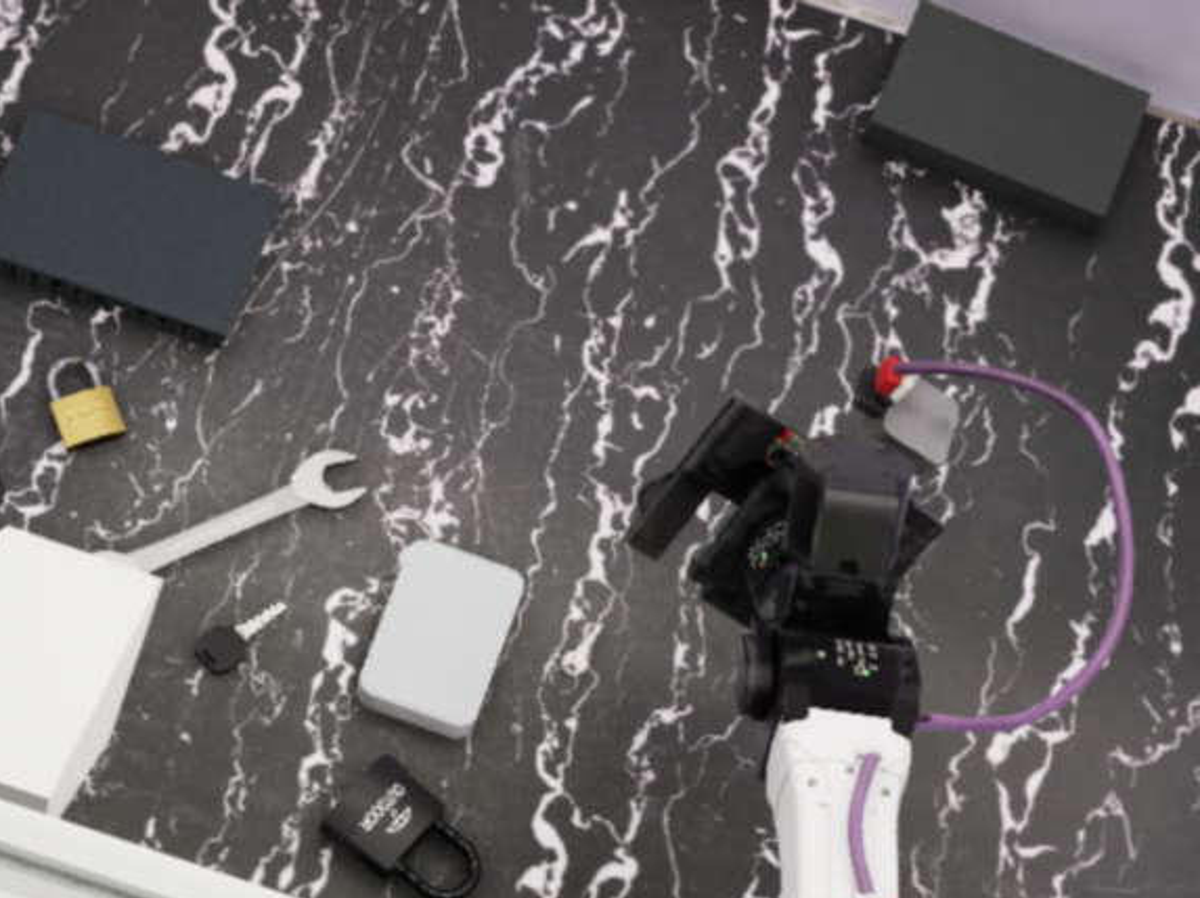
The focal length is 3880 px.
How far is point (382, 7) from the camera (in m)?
2.419
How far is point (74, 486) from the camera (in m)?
2.250
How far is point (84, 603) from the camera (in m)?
1.152
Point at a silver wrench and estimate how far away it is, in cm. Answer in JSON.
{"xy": [304, 480], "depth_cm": 226.5}
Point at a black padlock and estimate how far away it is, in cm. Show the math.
Location: (401, 819)
Edges: (350, 788), (466, 897)
Size in the image = √((466 - 350)² + (897 - 788)²) = 159 px
Physical size ≈ 8.9 cm
Depth = focal length × physical size / size in the image = 3880 × 8.9 / 159 = 217.2 cm
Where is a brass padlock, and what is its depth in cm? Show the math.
Location: (84, 423)
Edges: (52, 413), (110, 391)
Size in the image = √((110 - 52)² + (413 - 391)²) = 62 px
Physical size ≈ 3.6 cm
Depth = focal length × physical size / size in the image = 3880 × 3.6 / 62 = 225.3 cm
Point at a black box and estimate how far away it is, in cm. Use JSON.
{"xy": [172, 218], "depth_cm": 230.8}
